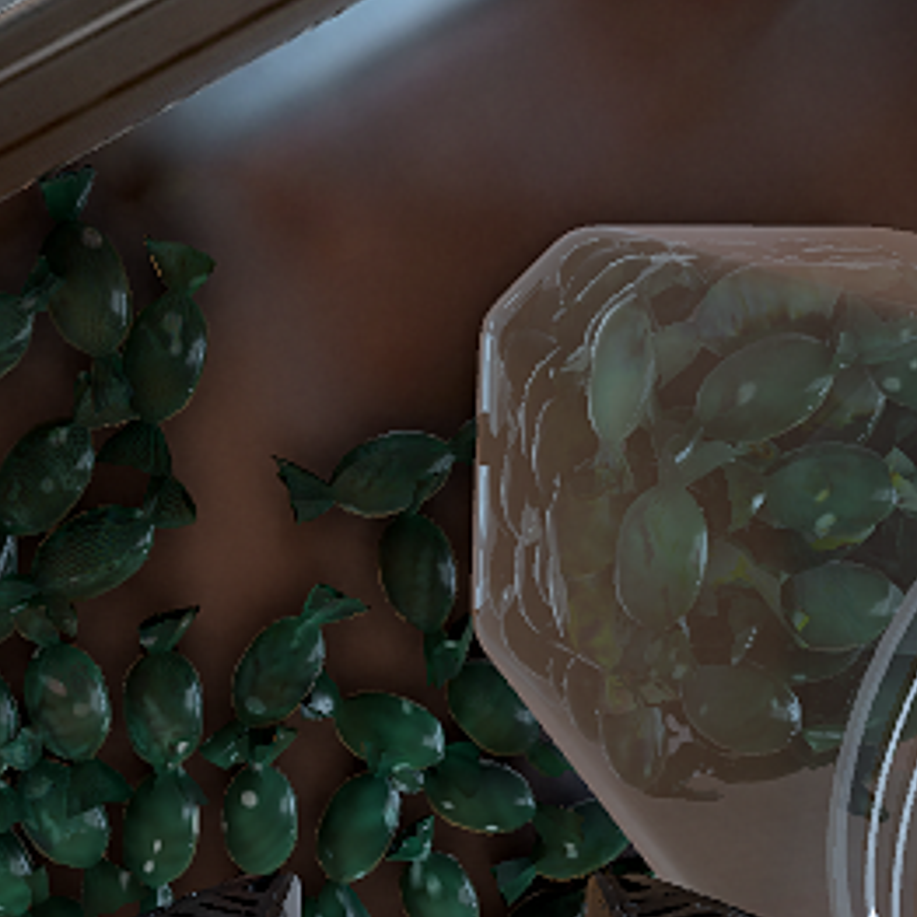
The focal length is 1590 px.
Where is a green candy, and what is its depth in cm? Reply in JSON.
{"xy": [33, 495], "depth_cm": 32.6}
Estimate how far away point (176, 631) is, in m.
0.343
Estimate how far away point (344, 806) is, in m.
0.364
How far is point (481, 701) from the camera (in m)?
0.362
